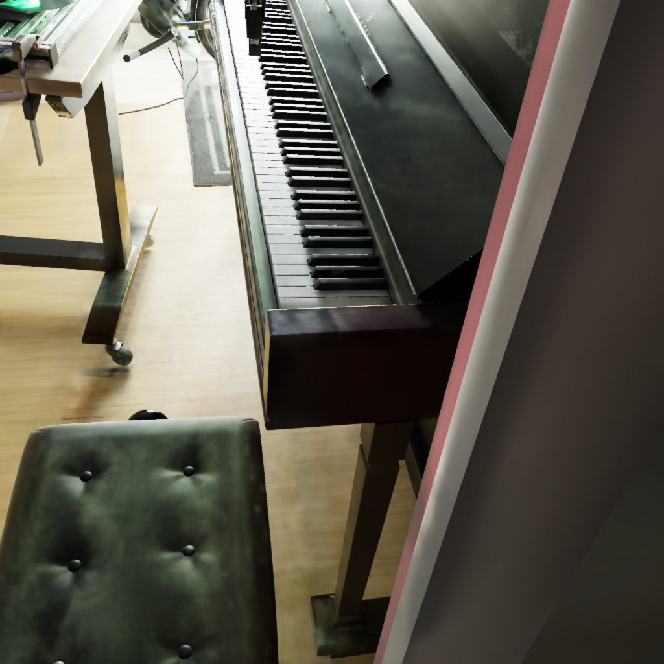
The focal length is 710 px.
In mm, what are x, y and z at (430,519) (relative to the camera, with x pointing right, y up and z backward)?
(82, -157, -594)

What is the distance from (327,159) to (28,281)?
124.8 cm

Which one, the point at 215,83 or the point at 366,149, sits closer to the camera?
the point at 366,149

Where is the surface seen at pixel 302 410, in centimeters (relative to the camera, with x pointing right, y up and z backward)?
(-3.5, -9.4, -85.2)

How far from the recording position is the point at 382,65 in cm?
113.8

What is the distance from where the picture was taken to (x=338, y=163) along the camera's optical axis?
1.179 m

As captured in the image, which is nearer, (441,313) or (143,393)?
(441,313)

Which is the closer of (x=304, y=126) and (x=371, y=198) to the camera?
(x=371, y=198)

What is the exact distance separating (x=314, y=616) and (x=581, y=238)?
42.14 inches

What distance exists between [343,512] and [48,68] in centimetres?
108.3

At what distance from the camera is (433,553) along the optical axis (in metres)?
0.591

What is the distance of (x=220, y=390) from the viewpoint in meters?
1.794

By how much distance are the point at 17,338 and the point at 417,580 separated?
61.01 inches

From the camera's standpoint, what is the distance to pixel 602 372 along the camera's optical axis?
457 mm

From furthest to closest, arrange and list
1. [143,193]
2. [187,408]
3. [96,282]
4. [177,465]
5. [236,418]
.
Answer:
[143,193]
[96,282]
[187,408]
[236,418]
[177,465]

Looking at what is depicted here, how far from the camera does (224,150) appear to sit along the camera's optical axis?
8.856 feet

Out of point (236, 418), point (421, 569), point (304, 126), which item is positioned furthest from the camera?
point (304, 126)

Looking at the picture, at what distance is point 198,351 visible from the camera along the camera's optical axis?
1892 millimetres

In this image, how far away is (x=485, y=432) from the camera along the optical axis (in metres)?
0.479

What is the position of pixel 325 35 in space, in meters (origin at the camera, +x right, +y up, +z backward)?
(-0.013, 0.573, -1.367)

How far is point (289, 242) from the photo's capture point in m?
0.996

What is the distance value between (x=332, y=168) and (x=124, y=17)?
0.785m

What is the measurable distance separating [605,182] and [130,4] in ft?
5.254
